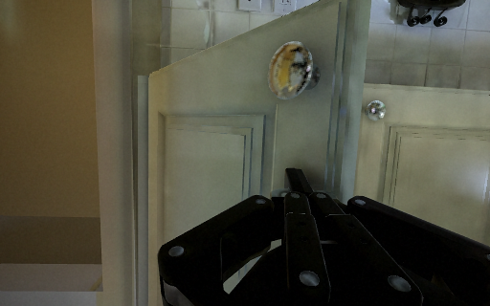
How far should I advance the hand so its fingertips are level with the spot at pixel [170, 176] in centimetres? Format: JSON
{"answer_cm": 17.0}
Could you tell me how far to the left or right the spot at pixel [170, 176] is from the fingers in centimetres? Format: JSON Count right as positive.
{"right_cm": -14.6}
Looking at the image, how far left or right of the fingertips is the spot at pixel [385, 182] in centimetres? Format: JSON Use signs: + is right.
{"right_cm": 23.2}
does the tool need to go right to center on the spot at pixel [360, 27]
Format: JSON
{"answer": true}
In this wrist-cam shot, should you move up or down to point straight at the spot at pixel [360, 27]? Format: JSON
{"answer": "up"}
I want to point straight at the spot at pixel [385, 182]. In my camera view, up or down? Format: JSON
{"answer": "down"}
